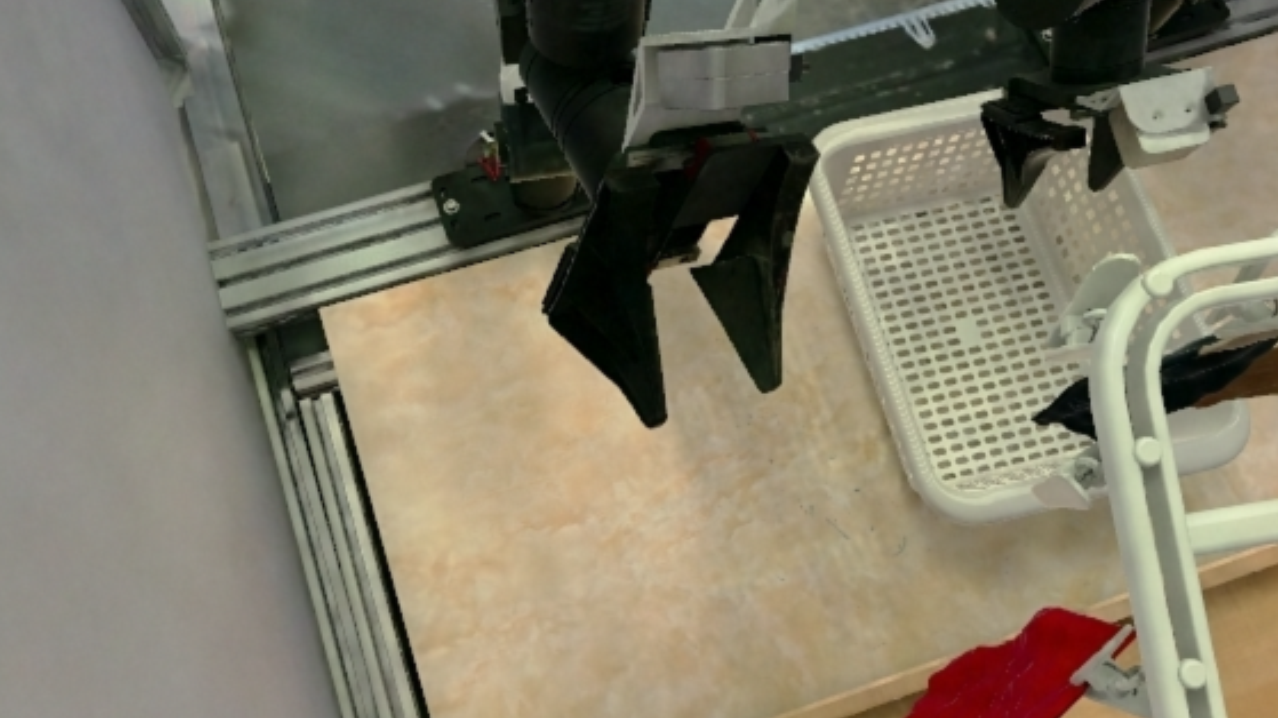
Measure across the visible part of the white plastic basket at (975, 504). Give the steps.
Real size ≈ 27.3 cm
Opposite edges: (862, 345), (1167, 237)
Apparent size = √((1167 - 862)² + (345 - 237)²) = 324 px
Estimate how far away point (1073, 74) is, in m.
0.654
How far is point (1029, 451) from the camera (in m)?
0.847
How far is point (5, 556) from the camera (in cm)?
34.6
